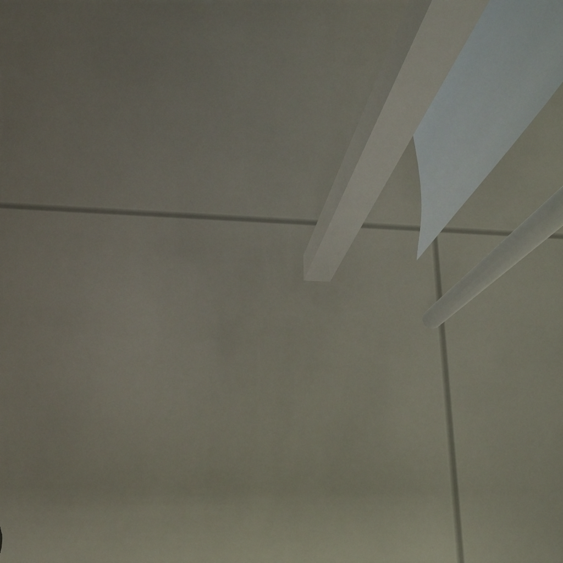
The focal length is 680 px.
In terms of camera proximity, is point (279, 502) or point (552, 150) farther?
point (552, 150)

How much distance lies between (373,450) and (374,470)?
2.0 cm

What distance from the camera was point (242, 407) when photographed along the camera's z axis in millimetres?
703

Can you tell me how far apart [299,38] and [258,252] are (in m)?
0.303

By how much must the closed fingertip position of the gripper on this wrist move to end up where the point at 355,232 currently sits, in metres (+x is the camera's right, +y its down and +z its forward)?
(0.067, -0.084, 0.525)

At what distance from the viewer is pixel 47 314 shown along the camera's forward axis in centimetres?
71.1

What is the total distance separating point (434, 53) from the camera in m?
0.395

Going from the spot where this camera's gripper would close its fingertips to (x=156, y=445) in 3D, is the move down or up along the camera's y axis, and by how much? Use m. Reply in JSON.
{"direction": "down", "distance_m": 0.126}

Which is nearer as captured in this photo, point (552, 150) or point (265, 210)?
point (265, 210)

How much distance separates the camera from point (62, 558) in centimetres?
63.5

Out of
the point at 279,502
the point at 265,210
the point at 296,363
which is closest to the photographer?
the point at 279,502

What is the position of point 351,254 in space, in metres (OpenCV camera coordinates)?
(0.080, -0.031, 0.778)

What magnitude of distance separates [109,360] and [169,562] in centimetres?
20.7

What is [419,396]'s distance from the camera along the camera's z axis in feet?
2.398

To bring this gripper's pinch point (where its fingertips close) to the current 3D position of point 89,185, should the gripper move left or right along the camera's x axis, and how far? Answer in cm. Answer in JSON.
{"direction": "left", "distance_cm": 22.0}

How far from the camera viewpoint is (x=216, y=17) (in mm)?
867

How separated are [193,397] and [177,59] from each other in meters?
0.418

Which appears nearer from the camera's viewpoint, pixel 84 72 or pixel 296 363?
pixel 296 363

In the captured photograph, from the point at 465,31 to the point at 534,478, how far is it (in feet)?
1.680

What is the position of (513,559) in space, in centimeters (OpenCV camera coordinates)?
(23.4, 28.1, 68.6)

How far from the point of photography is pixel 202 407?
27.50 inches

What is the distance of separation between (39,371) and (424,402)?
1.324 ft

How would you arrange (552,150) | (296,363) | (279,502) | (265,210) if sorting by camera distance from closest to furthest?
1. (279,502)
2. (296,363)
3. (265,210)
4. (552,150)

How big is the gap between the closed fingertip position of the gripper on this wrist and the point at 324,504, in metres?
0.601

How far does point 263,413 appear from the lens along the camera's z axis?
2.310 feet

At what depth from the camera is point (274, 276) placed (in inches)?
29.79

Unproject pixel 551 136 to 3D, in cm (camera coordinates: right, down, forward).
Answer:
(34.6, -18.6, 86.9)
